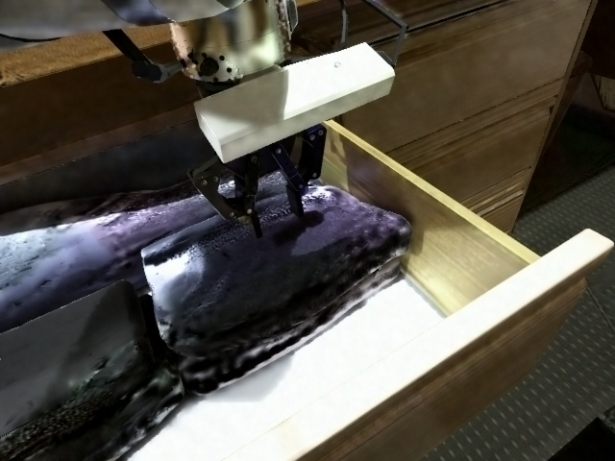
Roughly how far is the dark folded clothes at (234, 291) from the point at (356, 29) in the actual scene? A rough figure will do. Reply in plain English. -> The vector from the dark folded clothes at (234, 291) to the point at (356, 29) has a length of 17 inches.
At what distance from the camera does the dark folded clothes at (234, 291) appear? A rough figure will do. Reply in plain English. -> Looking through the camera, the dark folded clothes at (234, 291) are about 15 inches away.
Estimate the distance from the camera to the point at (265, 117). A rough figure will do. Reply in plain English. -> From the lens, the point at (265, 117) is about 9 inches away.
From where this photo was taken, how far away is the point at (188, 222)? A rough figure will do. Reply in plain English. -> The depth of the point at (188, 222) is 19 inches.
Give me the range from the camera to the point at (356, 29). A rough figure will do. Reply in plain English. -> The image puts the point at (356, 29) at a depth of 21 inches.
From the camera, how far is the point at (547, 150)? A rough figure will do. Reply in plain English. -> The point at (547, 150) is at a depth of 60 inches.
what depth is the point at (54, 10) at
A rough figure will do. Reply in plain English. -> Seen from the camera, the point at (54, 10) lies at a depth of 6 inches.
